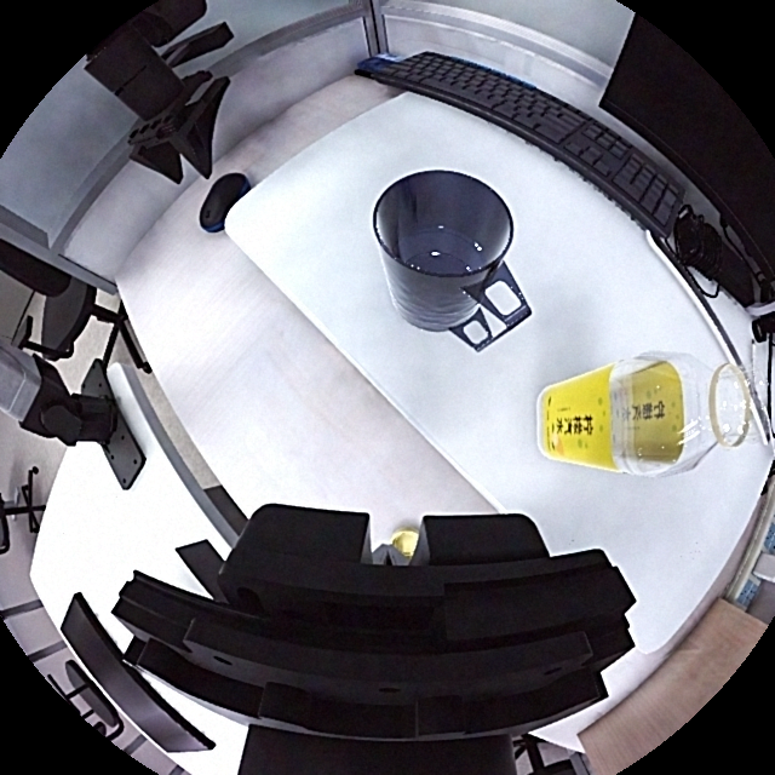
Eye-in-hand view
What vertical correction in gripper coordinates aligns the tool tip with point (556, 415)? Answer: Up 0.051 meters
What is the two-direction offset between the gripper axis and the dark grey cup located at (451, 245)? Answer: Right 0.042 meters and up 0.152 meters
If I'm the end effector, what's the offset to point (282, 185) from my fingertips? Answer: Left 0.117 meters, up 0.234 meters and forward 0.220 meters
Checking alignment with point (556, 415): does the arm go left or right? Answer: Right
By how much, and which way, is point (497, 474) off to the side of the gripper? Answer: Right 0.079 meters
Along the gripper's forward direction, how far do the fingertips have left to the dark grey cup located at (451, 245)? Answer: 0.119 meters
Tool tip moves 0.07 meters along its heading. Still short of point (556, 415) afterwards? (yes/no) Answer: No
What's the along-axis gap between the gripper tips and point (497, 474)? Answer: 0.073 meters
